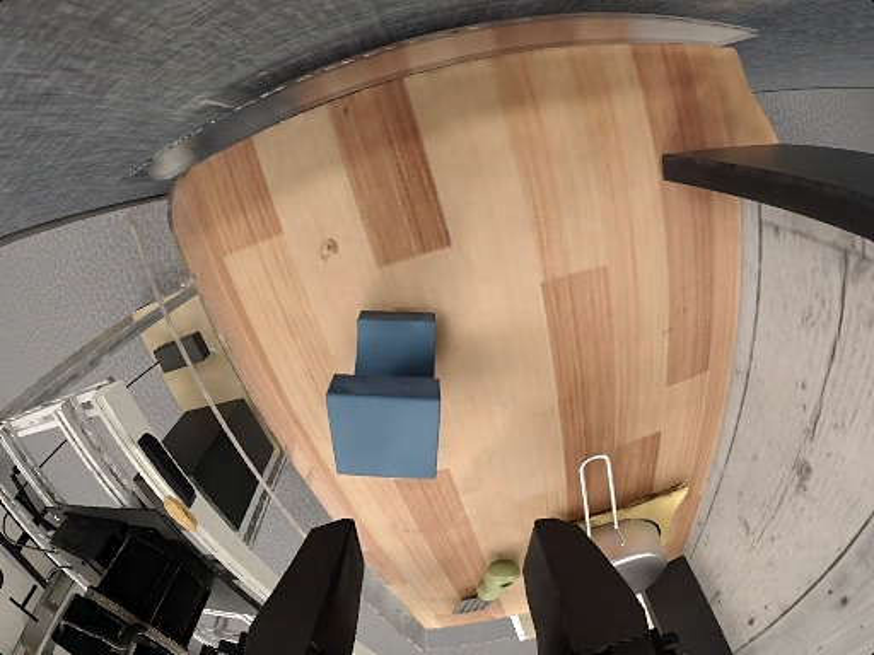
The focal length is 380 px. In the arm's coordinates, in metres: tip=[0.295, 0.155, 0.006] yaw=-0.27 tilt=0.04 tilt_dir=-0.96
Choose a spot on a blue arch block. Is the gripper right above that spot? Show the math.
Blue arch block: pixel (374, 427)
Going straight down, the gripper lands at: (435, 385)
Gap right in the image ≈ -0.018 m
Gap up in the image ≈ 0.025 m, after correcting for the viewing angle (in raw pixels, the point is below the landing spot)
Image right, in the arm's axes = (cos(yaw), sin(yaw)) = (cos(-0.27), sin(-0.27)) = (0.964, -0.267)
Image up, in the arm's axes = (-sin(yaw), cos(yaw)) = (0.267, 0.964)
Move = gap right × image right + gap up × image up = -0.018 × (0.964, -0.267) + 0.025 × (0.267, 0.964) = (-0.011, 0.029) m
Target = tip + move = (0.295, 0.155) + (-0.011, 0.029) = (0.284, 0.184) m
Distance to move = √((-0.011)² + 0.029²) = 0.031 m
Lined up (within 0.02 m)? 0.031 ≥ 0.02, so no
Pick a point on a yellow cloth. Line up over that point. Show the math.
Yellow cloth: pixel (640, 509)
Going straight down, the gripper lands at: (435, 385)
Gap right in the image ≈ 0.131 m
Gap up in the image ≈ -0.098 m
Image right, in the arm's axes = (cos(yaw), sin(yaw)) = (cos(-0.27), sin(-0.27)) = (0.964, -0.267)
Image up, in the arm's axes = (-sin(yaw), cos(yaw)) = (0.267, 0.964)
Move = gap right × image right + gap up × image up = 0.131 × (0.964, -0.267) + (-0.098) × (0.267, 0.964) = (0.100, -0.129) m
Target = tip + move = (0.295, 0.155) + (0.100, -0.129) = (0.395, 0.026) m
Distance to move = √(0.100² + (-0.129)²) = 0.163 m
Lined up already (within 0.02 m)? 0.163 ≥ 0.02, so no
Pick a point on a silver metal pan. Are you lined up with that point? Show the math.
Silver metal pan: pixel (639, 536)
Going straight down, the gripper lands at: (435, 385)
Gap right in the image ≈ 0.128 m
Gap up in the image ≈ -0.110 m
Image right, in the arm's axes = (cos(yaw), sin(yaw)) = (cos(-0.27), sin(-0.27)) = (0.964, -0.267)
Image up, in the arm's axes = (-sin(yaw), cos(yaw)) = (0.267, 0.964)
Move = gap right × image right + gap up × image up = 0.128 × (0.964, -0.267) + (-0.110) × (0.267, 0.964) = (0.094, -0.140) m
Target = tip + move = (0.295, 0.155) + (0.094, -0.140) = (0.389, 0.015) m
Distance to move = √(0.094² + (-0.140)²) = 0.169 m
Lined up (within 0.02 m)? 0.169 ≥ 0.02, so no
